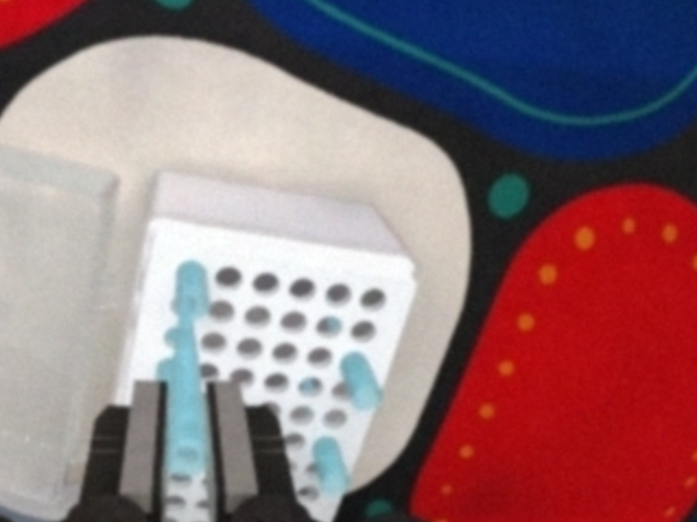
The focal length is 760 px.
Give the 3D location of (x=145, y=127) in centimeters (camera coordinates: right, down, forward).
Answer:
(-6.8, -4.4, 24.5)

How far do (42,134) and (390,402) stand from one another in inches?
6.82

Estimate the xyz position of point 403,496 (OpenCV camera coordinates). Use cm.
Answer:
(2.8, 10.7, 33.7)

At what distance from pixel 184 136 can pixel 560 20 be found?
0.464ft

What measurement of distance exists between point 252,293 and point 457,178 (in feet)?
0.332

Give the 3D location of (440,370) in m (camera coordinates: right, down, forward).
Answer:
(0.038, 0.045, 0.311)

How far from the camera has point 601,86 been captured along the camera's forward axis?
0.276 metres

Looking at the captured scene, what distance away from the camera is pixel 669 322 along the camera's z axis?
1.083ft

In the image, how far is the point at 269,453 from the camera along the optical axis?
0.134m

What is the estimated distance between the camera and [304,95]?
0.829ft

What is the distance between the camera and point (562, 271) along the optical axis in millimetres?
305

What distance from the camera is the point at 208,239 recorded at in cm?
20.9

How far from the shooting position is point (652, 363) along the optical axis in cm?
33.8

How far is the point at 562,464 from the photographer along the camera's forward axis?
0.350 metres

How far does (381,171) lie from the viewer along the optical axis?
27.0 centimetres
